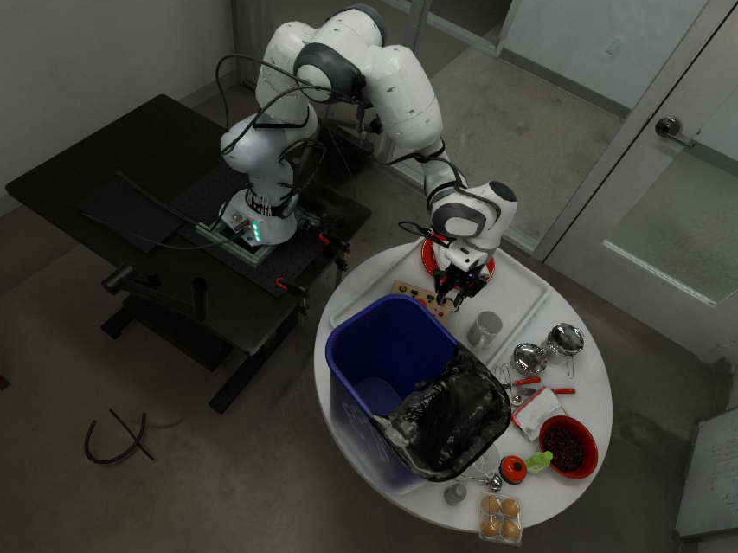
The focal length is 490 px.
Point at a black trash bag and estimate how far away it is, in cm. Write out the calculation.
Position in the image: (465, 426)
Endpoints: (416, 382), (480, 456)
Size in the image = sqrt((480 - 416)**2 + (456 - 382)**2) = 98 px
Physical size ~ 18.7 cm
Distance from the camera = focal length * physical size / size in the image = 490 * 18.7 / 98 = 93.5 cm
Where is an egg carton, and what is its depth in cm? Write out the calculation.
Position in the image: (506, 507)
Endpoints: (478, 518), (521, 518)
Size in the image = 521 - 478 = 43 px
Physical size ~ 10.1 cm
Distance from the camera = focal length * physical size / size in the image = 490 * 10.1 / 43 = 115.1 cm
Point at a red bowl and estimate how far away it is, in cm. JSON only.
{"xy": [574, 435], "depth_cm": 135.5}
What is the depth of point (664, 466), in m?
2.14
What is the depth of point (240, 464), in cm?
188.1
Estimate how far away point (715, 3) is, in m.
1.58
